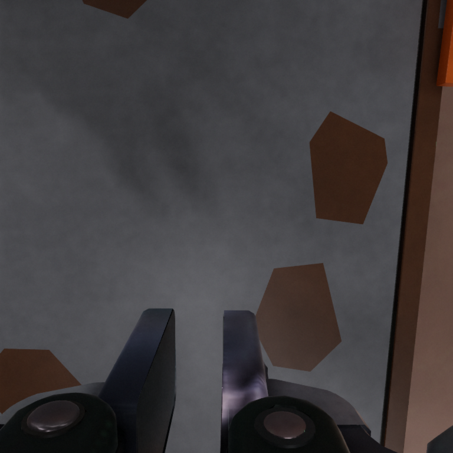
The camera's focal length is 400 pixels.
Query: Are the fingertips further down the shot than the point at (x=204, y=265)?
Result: Yes.
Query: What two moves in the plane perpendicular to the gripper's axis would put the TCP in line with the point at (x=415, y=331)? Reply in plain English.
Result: The in-plane displacement from the gripper axis to the point at (x=415, y=331) amounts to 3.0 in right and 0.8 in down.
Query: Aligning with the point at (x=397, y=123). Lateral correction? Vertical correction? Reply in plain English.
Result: Lining up the fingers on the point at (x=397, y=123) means moving them 2.6 in right and 2.1 in up.
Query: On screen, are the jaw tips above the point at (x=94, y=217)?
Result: No.
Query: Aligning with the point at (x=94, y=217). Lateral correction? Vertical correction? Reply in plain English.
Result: Lining up the fingers on the point at (x=94, y=217) means moving them 1.5 in left and 0.9 in up.
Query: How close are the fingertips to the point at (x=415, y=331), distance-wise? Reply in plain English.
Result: Distance from the claw tips to the point at (x=415, y=331) is estimated at 3.9 in.
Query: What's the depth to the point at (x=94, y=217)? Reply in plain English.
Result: From the look of it, the point at (x=94, y=217) is 5.4 in from the camera.
